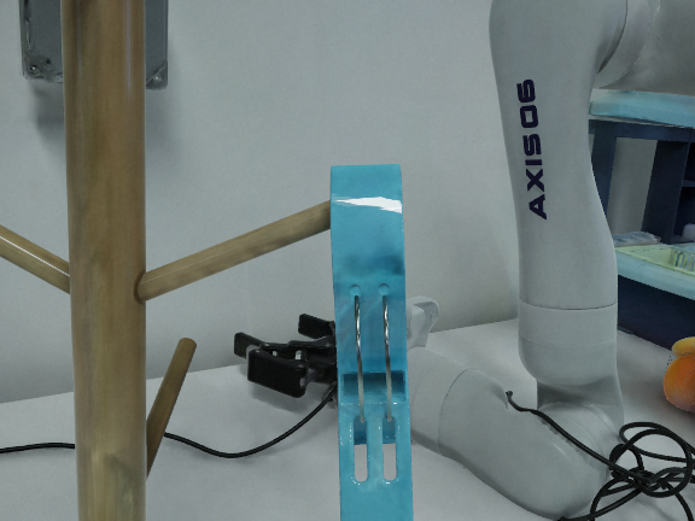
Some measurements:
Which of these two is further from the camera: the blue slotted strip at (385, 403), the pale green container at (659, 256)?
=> the pale green container
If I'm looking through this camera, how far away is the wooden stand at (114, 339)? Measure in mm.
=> 207 millimeters
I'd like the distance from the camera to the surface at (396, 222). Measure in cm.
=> 18.9 centimeters
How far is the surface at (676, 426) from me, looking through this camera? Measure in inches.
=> 23.6 inches
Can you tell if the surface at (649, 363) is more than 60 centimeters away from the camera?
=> yes
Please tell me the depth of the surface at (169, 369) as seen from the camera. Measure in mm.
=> 292 millimeters
